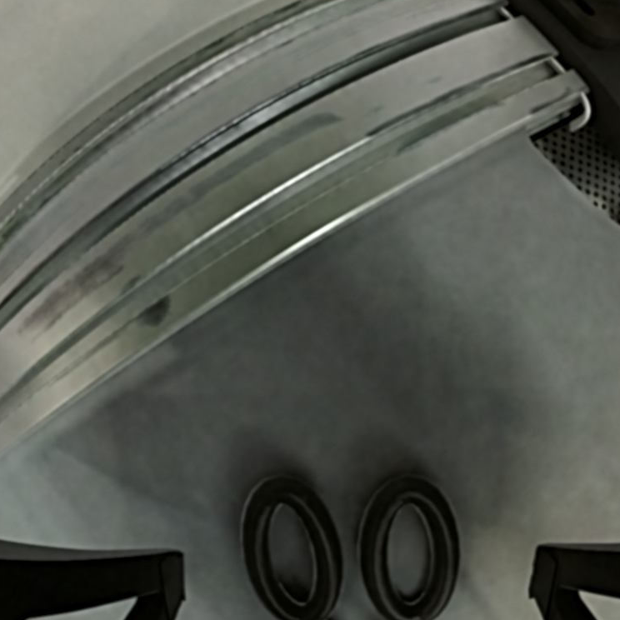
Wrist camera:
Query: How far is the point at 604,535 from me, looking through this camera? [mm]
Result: Approximately 98 mm
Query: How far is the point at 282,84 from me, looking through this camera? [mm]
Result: Approximately 120 mm
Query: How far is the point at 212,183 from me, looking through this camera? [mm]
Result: Approximately 120 mm
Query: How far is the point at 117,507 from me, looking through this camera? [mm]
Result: Approximately 120 mm
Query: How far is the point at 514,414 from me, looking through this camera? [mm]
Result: Approximately 107 mm
